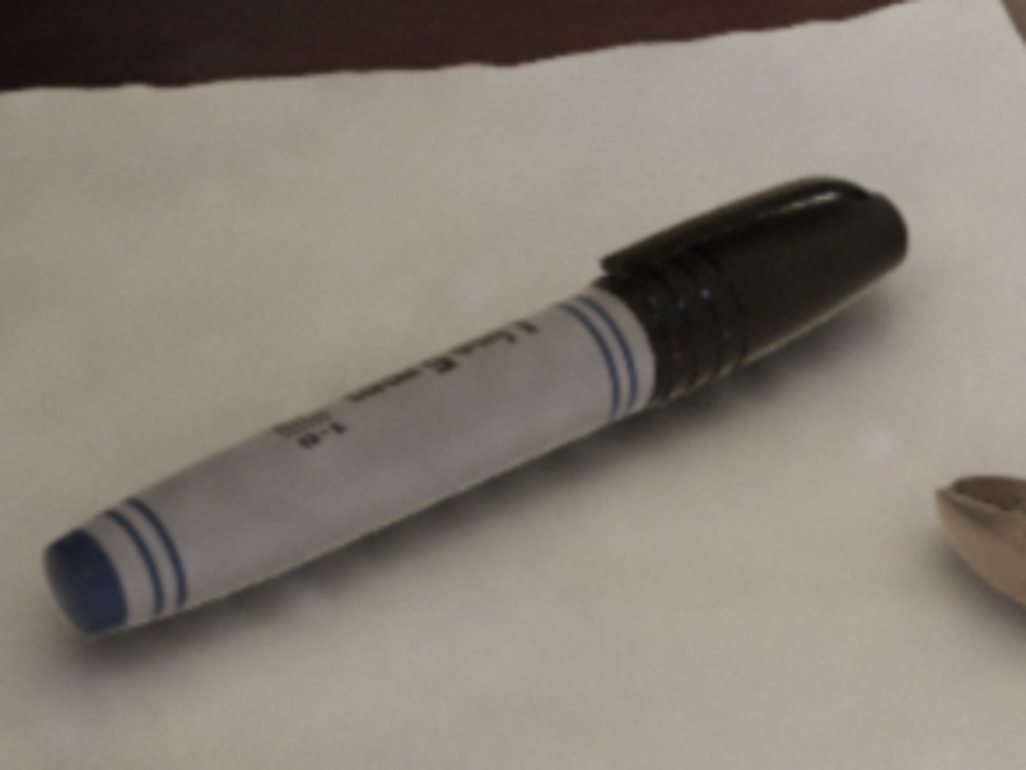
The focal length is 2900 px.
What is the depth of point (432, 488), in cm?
37.2
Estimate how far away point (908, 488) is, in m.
0.38
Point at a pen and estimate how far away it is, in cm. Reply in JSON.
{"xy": [579, 376], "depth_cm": 38.4}
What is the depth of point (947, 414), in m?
0.40
